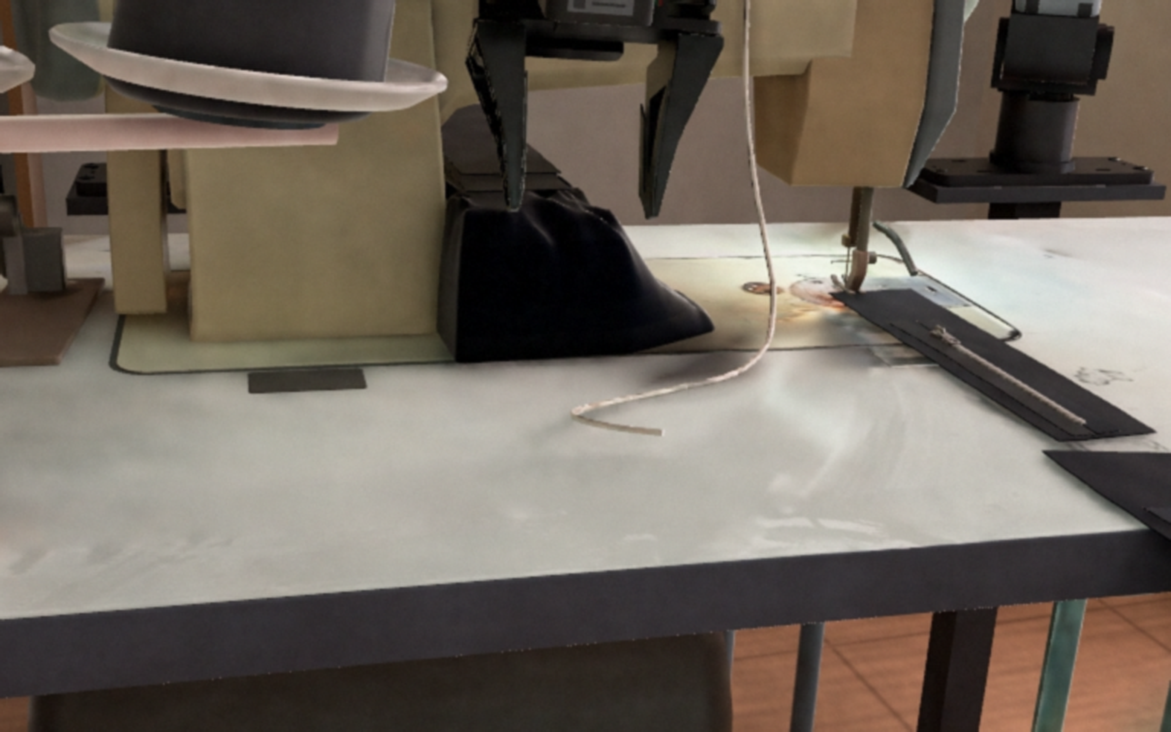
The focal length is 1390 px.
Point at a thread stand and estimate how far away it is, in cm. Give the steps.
Position in the image: (127, 64)
Edges: (61, 48), (434, 94)
Apparent size = √((434 − 61)² + (94 − 48)²) = 376 px
Real size ≈ 11.7 cm
Depth = focal length × real size ÷ apparent size = 1390 × 11.7 ÷ 376 = 43.3 cm
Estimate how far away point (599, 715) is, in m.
0.602
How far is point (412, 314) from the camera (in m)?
0.745
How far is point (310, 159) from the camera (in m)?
0.705
